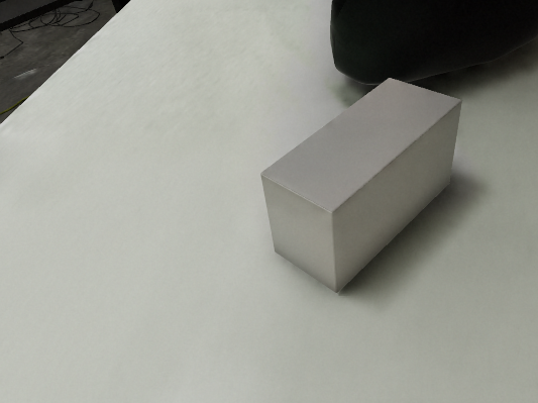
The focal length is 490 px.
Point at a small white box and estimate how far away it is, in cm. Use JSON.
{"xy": [330, 204], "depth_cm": 19.0}
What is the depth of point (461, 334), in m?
0.198
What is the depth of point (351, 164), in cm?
20.6
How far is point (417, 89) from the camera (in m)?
0.238
